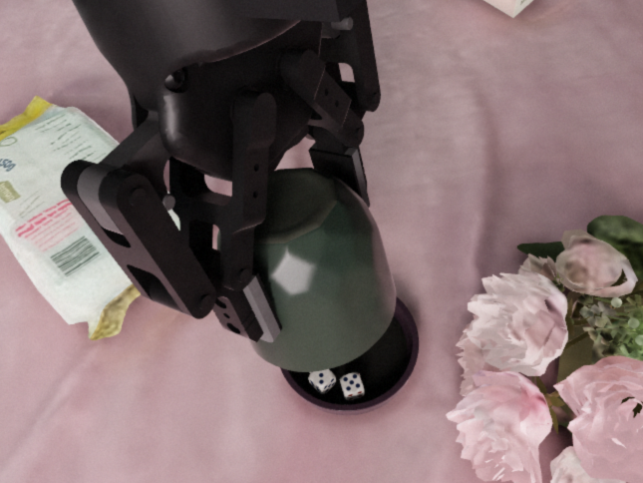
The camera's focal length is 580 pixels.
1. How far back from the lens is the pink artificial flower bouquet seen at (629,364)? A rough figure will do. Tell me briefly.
Depth: 26 centimetres.
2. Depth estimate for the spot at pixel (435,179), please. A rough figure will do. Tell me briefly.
Around 42 centimetres.
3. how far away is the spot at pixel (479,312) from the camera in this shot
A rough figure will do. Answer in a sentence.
It's roughly 30 centimetres from the lens.
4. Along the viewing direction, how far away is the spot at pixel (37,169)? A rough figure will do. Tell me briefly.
Looks like 42 centimetres.
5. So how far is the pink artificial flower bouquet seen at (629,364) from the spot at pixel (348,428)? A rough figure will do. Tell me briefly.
Close to 15 centimetres.
